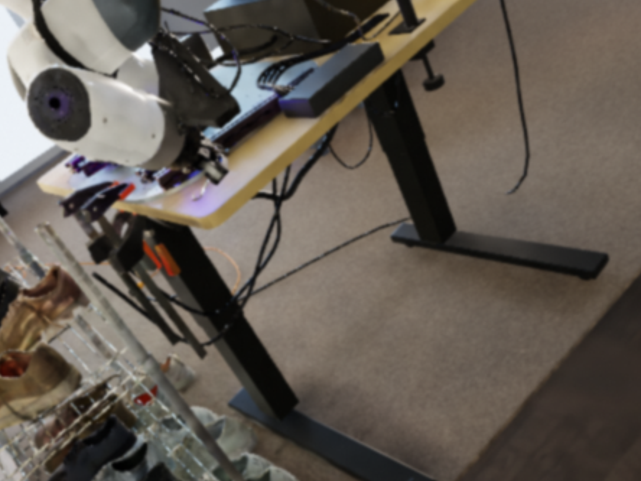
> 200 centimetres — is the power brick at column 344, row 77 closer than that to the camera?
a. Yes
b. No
a
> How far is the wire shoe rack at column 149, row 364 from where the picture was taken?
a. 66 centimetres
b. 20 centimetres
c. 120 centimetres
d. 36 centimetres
c
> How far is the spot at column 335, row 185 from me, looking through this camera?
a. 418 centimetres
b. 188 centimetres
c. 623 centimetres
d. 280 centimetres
d
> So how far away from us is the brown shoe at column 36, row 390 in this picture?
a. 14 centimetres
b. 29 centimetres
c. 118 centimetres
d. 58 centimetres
c
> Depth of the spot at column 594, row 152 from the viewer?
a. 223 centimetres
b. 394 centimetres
a
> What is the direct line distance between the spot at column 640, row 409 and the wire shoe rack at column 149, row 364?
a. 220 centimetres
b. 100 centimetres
b
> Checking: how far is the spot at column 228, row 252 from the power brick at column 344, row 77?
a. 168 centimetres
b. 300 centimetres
a
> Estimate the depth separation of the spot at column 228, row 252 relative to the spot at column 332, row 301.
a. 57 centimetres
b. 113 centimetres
a
